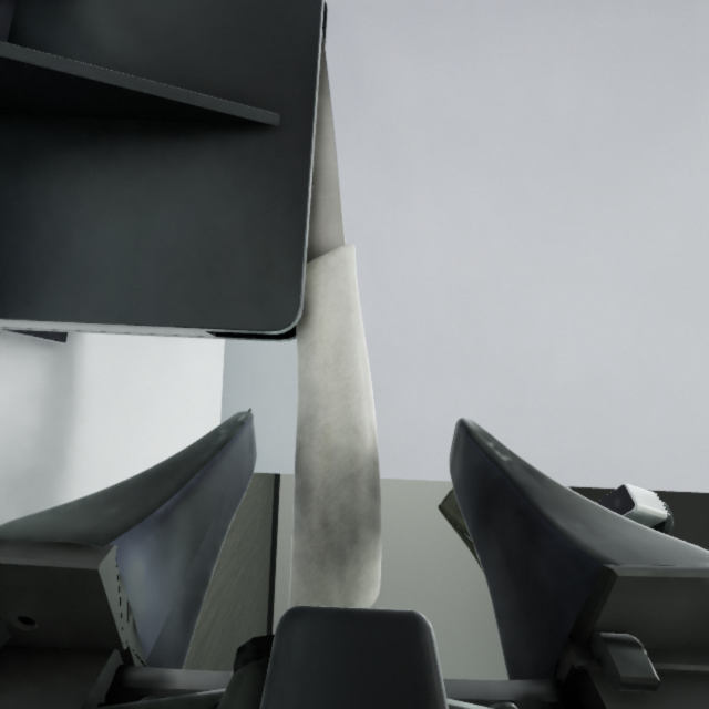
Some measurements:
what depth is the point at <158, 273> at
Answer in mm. 116
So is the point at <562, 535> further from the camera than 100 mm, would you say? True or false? false
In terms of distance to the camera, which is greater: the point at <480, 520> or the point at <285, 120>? point at <285, 120>
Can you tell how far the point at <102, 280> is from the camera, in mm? 115
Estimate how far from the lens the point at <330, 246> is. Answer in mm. 128
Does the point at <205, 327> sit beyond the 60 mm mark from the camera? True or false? true
